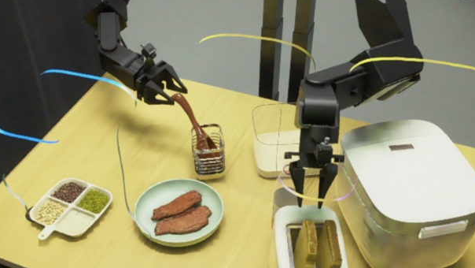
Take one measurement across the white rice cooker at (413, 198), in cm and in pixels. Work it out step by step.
Real size: about 34.2 cm
Edges: (377, 123), (446, 266)
Apparent size = sqrt((446 - 377)^2 + (266 - 123)^2) = 159 px
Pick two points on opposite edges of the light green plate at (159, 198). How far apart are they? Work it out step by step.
Real size: about 20.8 cm
Edges: (133, 212), (223, 212)
Apparent size = 223 - 133 = 90 px
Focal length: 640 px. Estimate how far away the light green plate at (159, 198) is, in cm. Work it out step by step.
Depth = focal length * real size / apparent size = 640 * 20.8 / 90 = 147.9 cm
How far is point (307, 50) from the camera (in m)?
1.87
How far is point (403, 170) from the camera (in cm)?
130.4
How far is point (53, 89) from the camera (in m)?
2.53
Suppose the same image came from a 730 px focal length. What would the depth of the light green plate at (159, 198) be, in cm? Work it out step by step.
Depth = focal length * real size / apparent size = 730 * 20.8 / 90 = 168.7 cm
